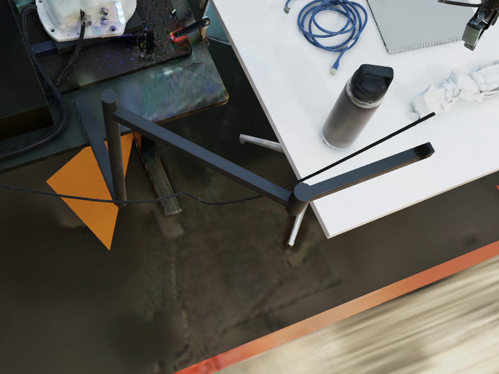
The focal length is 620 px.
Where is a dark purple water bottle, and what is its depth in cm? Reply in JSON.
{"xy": [334, 129], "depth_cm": 138.7}
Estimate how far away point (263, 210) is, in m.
2.18
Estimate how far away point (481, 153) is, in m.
1.50
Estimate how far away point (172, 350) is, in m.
2.01
